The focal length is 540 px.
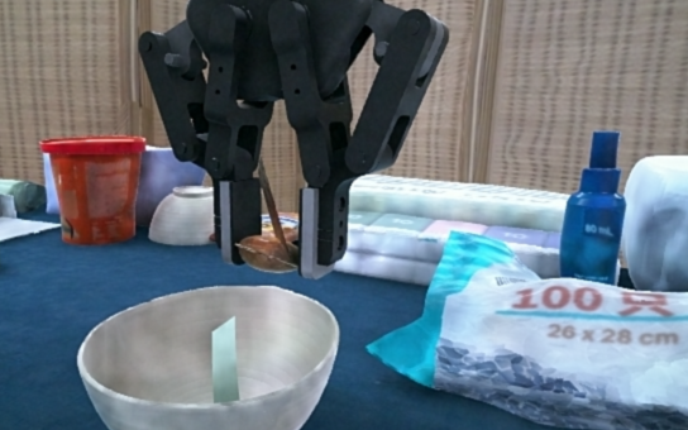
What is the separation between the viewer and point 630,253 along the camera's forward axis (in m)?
0.467

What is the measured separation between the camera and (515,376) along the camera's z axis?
306 millimetres

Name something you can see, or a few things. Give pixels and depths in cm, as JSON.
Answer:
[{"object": "brown wrapper", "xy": [280, 262], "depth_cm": 21.9}, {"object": "blue spray bottle", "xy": [595, 202], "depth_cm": 40.9}, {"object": "beige bowl", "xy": [287, 335], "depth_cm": 29.1}, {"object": "white plastic package", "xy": [562, 357], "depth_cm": 30.9}, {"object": "pale flat strip", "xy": [228, 369], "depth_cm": 25.3}]

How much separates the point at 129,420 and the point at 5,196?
64.3 centimetres

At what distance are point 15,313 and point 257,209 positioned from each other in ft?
0.929

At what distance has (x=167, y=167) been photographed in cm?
68.2

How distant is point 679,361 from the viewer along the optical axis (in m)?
0.286

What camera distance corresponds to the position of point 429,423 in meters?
0.288

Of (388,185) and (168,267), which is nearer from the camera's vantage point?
(168,267)

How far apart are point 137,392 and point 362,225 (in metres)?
0.306

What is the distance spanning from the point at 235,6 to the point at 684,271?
0.384 metres

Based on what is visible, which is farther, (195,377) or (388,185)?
(388,185)

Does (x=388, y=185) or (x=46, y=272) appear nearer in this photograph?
(x=46, y=272)

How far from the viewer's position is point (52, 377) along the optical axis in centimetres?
31.2

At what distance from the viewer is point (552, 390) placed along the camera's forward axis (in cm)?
29.8

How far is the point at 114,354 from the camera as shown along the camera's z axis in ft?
0.848

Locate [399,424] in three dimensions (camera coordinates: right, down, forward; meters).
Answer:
(0.029, 0.111, 0.285)

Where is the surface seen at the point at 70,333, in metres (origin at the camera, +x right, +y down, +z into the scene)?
(-0.198, 0.085, 0.374)
